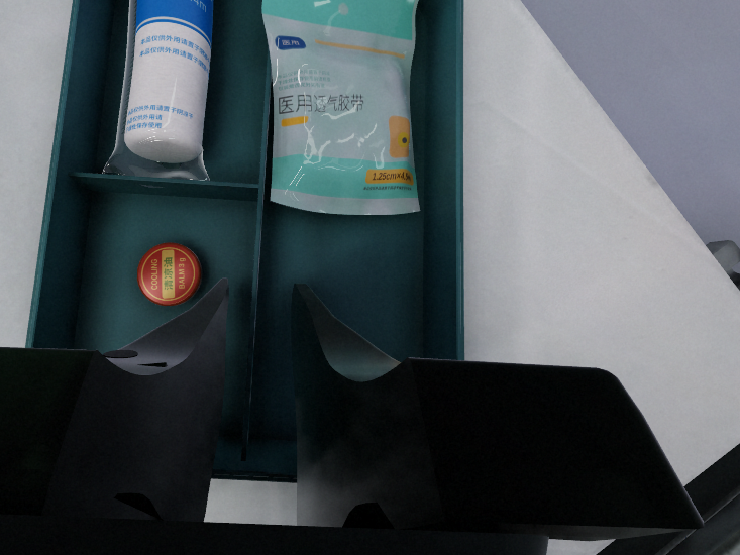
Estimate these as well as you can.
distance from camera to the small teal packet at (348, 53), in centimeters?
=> 16.1cm
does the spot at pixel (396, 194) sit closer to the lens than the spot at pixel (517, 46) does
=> Yes
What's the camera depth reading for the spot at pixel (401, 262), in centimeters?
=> 18.0cm
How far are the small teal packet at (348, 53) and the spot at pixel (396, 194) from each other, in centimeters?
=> 6.3cm
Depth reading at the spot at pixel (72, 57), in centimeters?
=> 11.5cm
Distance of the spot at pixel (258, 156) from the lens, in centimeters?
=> 16.3cm
